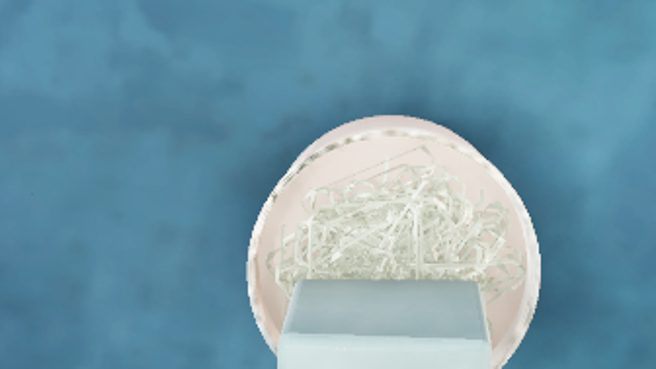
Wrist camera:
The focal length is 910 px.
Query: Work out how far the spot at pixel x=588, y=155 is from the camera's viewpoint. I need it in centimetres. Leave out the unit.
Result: 21.6
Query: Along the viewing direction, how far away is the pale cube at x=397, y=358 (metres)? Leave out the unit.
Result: 0.151
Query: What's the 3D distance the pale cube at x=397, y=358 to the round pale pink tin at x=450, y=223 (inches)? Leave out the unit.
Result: 1.6
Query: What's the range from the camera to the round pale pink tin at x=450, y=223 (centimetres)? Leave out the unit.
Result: 18.3
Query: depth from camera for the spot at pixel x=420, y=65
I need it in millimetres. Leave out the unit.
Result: 215
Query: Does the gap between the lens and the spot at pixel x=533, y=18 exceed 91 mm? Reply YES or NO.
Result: YES
